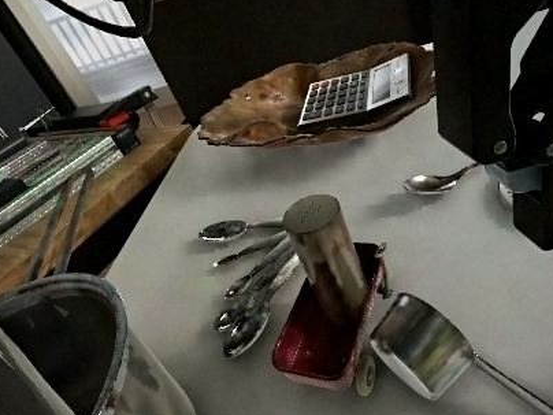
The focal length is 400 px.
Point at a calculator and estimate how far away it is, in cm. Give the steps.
Pixel: (337, 108)
Opposite edges: (301, 115), (410, 79)
Apparent span = sqrt((410 - 301)^2 + (115 - 79)^2) = 115 px
Physical span: about 13.7 cm
Distance from the camera = focal length * physical span / apparent span = 400 * 13.7 / 115 = 47.7 cm
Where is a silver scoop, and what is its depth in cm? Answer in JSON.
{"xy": [415, 336], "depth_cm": 20.8}
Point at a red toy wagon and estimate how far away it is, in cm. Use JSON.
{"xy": [300, 352], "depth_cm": 24.6}
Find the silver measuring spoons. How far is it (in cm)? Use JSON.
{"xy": [247, 332], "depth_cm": 30.2}
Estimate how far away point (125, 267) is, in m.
0.42
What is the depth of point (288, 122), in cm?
55.4
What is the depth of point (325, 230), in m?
0.21
